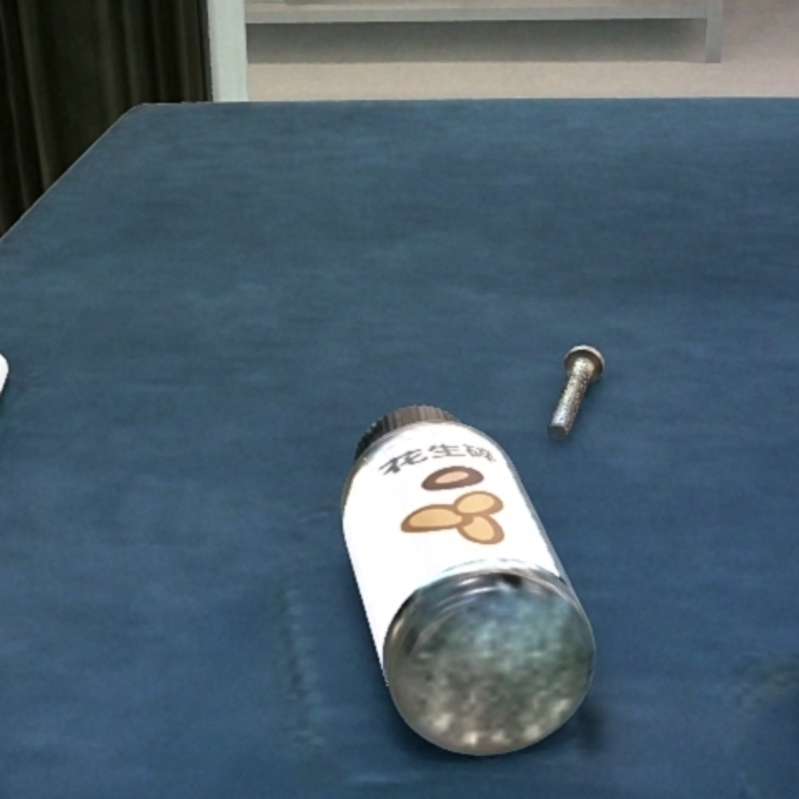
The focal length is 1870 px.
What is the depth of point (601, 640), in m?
0.551
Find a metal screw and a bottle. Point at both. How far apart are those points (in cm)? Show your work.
Metal screw: at (578, 368), depth ≈ 69.3 cm
Bottle: at (443, 528), depth ≈ 50.8 cm
Offset across the image ≈ 8.2 cm
Depth offset = 69.3 - 50.8 = 18.5 cm
Distance = √(offset across the image² + depth offset²) = √(8.2² + 18.5²) = 20.2 cm
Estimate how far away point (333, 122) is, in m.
1.014
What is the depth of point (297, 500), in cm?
63.9
